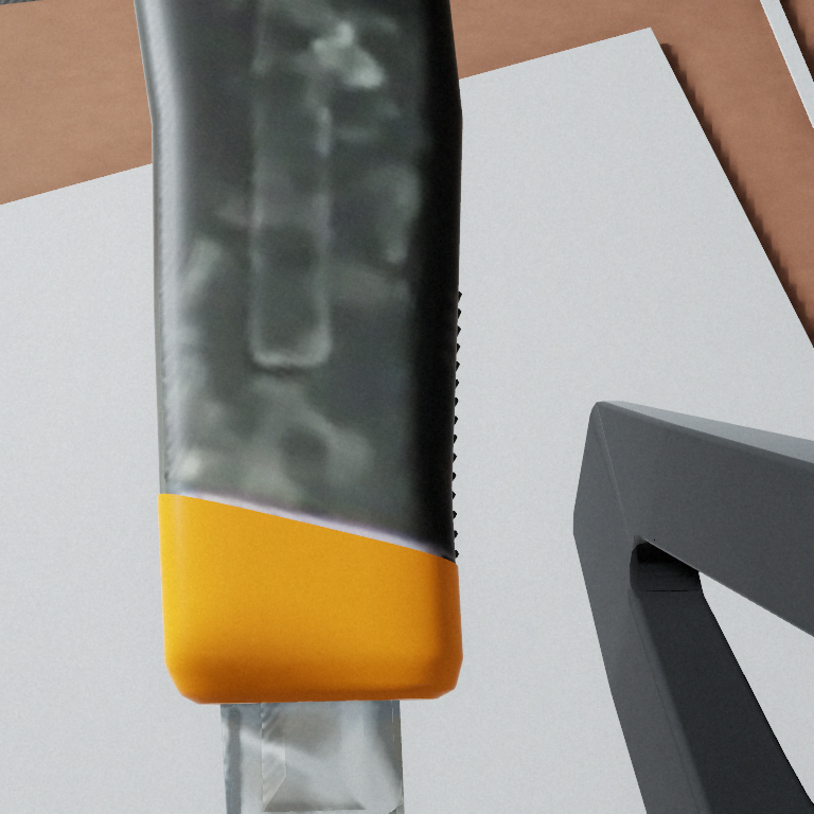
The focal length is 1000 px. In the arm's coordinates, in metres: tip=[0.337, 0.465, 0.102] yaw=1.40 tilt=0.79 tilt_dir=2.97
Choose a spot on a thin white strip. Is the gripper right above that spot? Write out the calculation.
Thin white strip: at (803, 75)
Spot straight below the gripper: (275, 505)
Offset right in the image ≈ 0.127 m
Offset up in the image ≈ 0.124 m
Image right, in the arm's axes = (cos(yaw), sin(yaw)) = (cos(1.40), sin(1.40)) = (0.170, 0.985)
Image up, in the arm's axes = (-sin(yaw), cos(yaw)) = (-0.985, 0.170)
Move = offset right × image right + offset up × image up = 0.127 × (0.170, 0.985) + 0.124 × (-0.985, 0.170) = (-0.101, 0.146) m
Target = tip + move = (0.337, 0.465) + (-0.101, 0.146) = (0.236, 0.611) m
Length of the move = √((-0.101)² + 0.146²) = 0.178 m
Lined up (within 0.02 m)? 0.178 ≥ 0.02, so no
